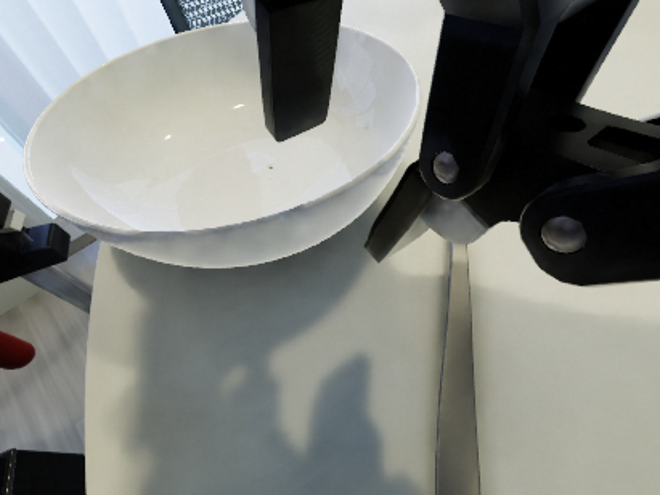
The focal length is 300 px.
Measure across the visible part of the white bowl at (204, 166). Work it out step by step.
Actual span ≈ 16.3 cm
Edge pixels: (24, 144), (407, 144)
Span in the image = 407 - 24 = 383 px
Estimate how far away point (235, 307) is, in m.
0.143
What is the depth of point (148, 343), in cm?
13.5
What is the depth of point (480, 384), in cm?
11.7
